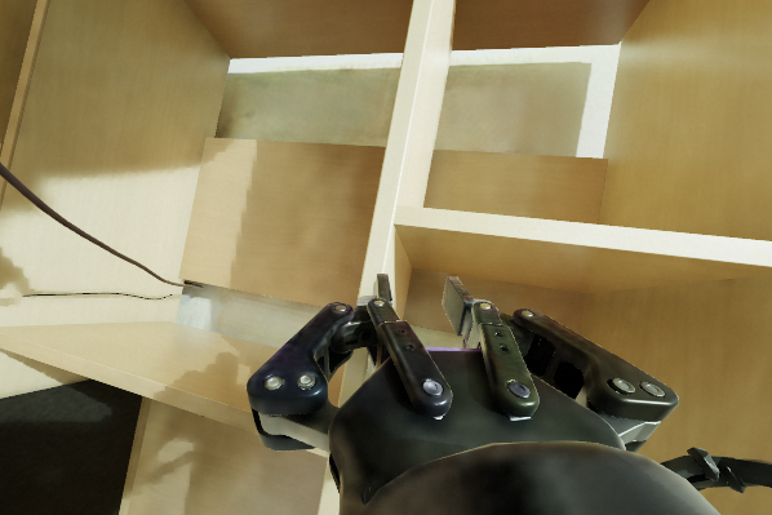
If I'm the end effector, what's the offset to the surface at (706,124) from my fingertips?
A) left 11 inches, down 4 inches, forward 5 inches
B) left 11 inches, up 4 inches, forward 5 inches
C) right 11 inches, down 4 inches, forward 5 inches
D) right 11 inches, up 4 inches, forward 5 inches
D
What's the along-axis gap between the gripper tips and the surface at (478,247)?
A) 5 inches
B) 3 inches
B
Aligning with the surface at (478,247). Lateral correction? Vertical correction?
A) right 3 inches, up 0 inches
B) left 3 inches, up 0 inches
A
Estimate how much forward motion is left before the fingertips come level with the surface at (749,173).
2 inches
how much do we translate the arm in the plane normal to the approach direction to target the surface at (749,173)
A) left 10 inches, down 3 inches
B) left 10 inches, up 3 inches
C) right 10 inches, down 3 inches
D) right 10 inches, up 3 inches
D
